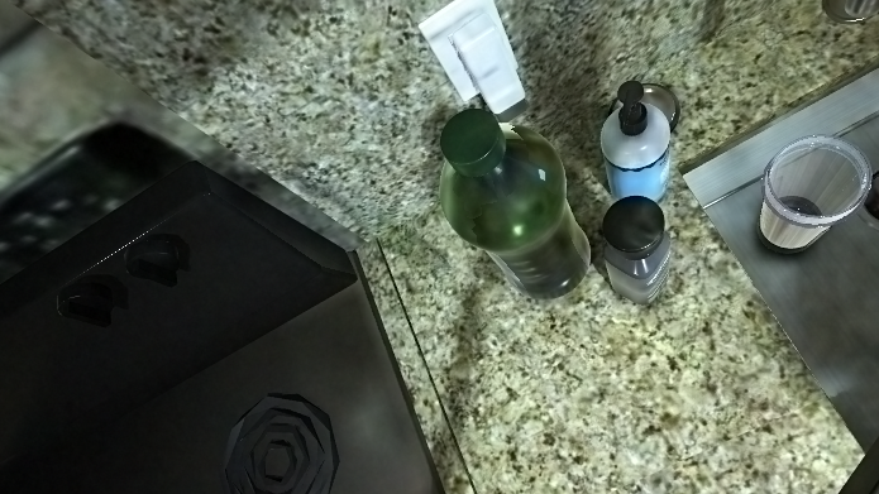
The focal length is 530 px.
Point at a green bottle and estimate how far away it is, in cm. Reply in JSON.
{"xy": [516, 216], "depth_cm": 41.8}
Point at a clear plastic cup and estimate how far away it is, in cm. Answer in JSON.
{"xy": [803, 182], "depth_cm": 65.7}
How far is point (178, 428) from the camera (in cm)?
73.6
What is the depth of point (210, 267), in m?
0.535
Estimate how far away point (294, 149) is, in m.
0.526
